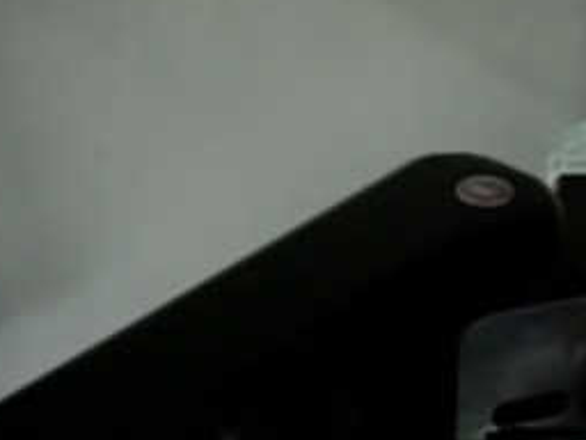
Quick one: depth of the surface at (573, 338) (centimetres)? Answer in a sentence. From the lens, the surface at (573, 338) is about 12.1 centimeters away.
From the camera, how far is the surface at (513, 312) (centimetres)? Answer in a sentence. The surface at (513, 312) lies at roughly 11.8 centimeters from the camera.
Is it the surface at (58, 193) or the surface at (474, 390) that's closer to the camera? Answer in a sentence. In this photo, of the surface at (58, 193) and the surface at (474, 390), the one closer to the camera is the surface at (474, 390).
